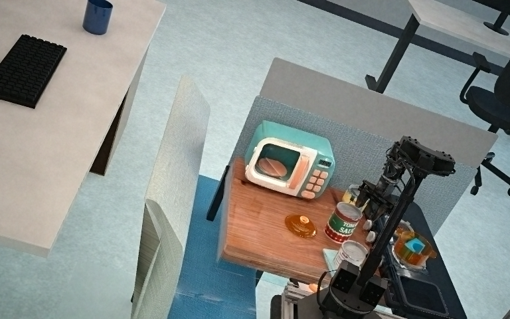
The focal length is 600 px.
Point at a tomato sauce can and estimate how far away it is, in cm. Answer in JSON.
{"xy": [340, 234], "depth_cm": 148.7}
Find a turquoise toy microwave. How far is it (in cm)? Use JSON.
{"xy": [291, 153], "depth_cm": 153.3}
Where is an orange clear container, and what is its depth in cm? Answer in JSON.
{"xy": [406, 238], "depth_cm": 150.8}
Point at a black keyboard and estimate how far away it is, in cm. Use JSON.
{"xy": [24, 80], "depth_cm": 151.0}
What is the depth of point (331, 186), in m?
1.730
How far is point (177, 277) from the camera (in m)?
1.233
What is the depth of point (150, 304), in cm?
127.7
